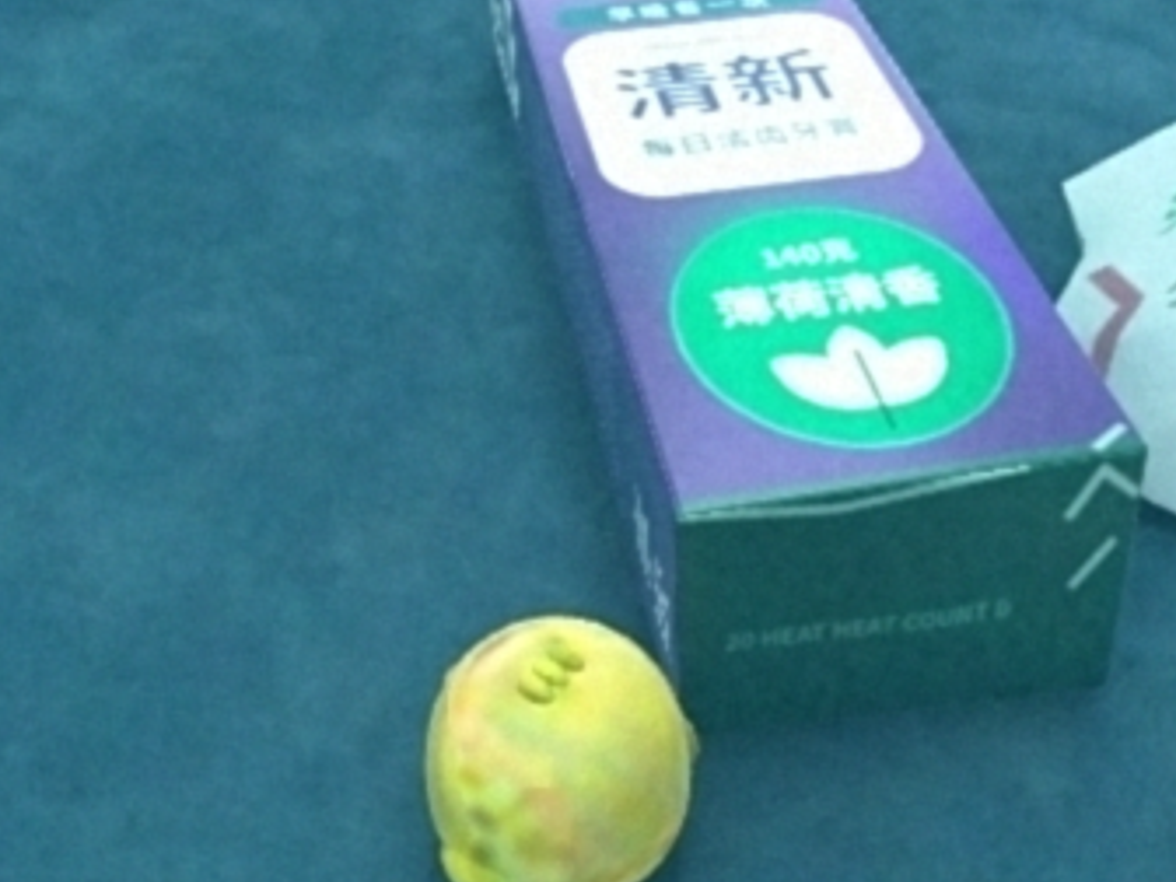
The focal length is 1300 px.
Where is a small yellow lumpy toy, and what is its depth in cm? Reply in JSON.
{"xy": [512, 806], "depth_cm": 13.4}
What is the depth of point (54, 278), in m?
0.232
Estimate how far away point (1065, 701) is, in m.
0.171
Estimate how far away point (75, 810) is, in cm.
16.2
